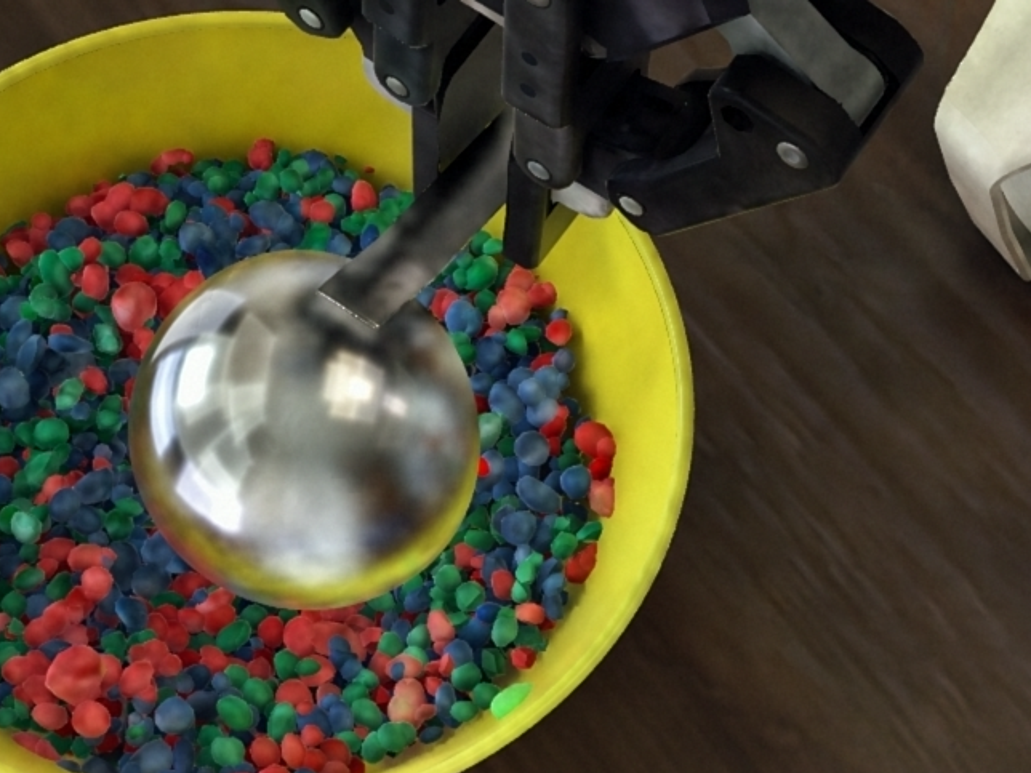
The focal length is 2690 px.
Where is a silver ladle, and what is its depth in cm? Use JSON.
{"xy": [276, 380], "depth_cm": 44.9}
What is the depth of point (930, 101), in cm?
62.6
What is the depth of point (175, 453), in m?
0.456
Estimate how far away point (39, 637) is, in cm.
51.9
